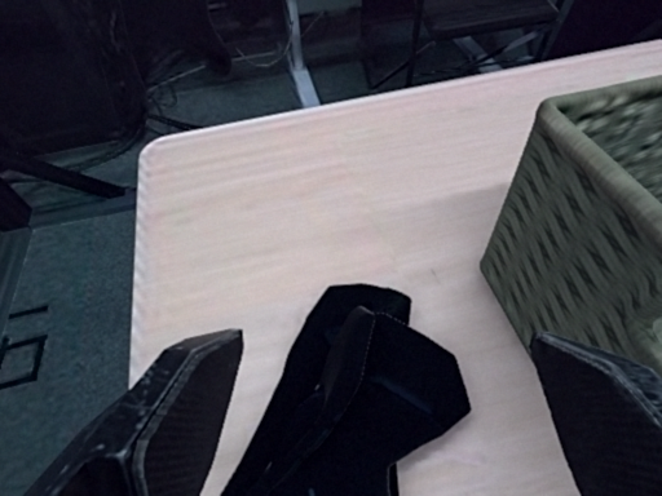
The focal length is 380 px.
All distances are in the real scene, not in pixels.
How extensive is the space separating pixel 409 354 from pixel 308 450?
7.2 centimetres

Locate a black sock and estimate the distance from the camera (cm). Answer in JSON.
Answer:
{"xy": [330, 448], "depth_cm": 17.4}

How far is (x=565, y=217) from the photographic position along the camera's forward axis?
0.165m

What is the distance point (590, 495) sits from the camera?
71mm

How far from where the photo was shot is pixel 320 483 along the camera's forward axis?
0.555 feet

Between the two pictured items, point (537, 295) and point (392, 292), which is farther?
point (392, 292)

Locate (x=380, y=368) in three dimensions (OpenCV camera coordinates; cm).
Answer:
(2.6, 6.4, 20.4)

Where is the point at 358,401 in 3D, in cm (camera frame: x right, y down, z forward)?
(1.4, 7.4, 18.6)

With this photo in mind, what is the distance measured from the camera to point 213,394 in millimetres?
82

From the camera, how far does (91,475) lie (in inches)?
2.03

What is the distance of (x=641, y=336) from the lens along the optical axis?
0.459ft

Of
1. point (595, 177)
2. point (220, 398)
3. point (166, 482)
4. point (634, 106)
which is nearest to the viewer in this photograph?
point (166, 482)

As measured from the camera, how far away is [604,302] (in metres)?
0.155

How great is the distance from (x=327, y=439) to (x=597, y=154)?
0.528 ft

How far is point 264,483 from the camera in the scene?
16.9cm

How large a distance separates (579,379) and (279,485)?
0.458 feet

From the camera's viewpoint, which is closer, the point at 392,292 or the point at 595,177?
the point at 595,177

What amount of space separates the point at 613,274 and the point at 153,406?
0.163m
